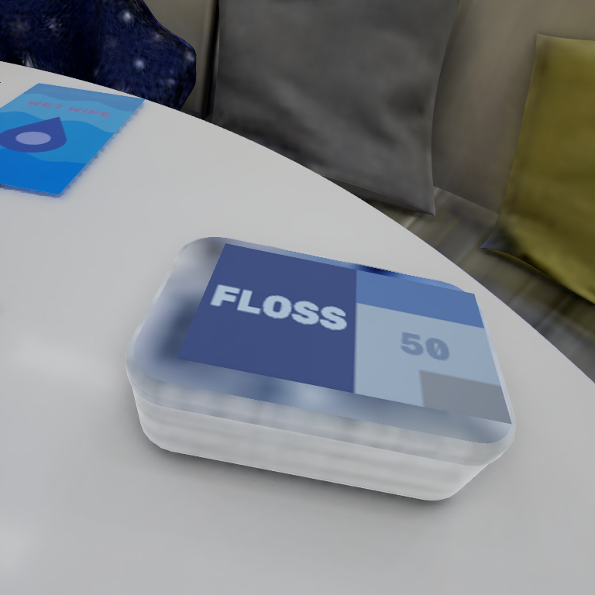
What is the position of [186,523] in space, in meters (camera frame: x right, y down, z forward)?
(-0.026, 0.054, 0.101)

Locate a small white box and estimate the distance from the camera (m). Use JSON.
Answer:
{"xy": [431, 407], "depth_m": 0.096}

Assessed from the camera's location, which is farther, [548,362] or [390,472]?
[548,362]

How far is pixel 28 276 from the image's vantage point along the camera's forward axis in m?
0.150

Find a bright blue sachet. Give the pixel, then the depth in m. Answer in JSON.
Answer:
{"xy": [56, 147], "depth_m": 0.211}

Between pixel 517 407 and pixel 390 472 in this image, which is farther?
pixel 517 407

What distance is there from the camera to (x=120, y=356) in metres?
0.132

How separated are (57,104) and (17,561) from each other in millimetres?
243

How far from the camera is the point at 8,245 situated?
0.160 metres

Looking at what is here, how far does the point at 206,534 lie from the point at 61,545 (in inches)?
1.23

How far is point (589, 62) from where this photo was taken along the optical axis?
1.938ft

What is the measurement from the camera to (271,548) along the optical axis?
0.100 meters

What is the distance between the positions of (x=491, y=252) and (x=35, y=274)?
62.4 cm

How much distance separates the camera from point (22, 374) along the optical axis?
12.2 centimetres

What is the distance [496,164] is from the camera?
0.721m

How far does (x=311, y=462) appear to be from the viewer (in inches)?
4.07

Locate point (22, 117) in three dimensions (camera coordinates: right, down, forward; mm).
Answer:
(-149, -97, 229)

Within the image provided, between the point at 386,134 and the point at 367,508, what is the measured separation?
61.3 centimetres

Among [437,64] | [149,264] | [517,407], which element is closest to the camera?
[517,407]
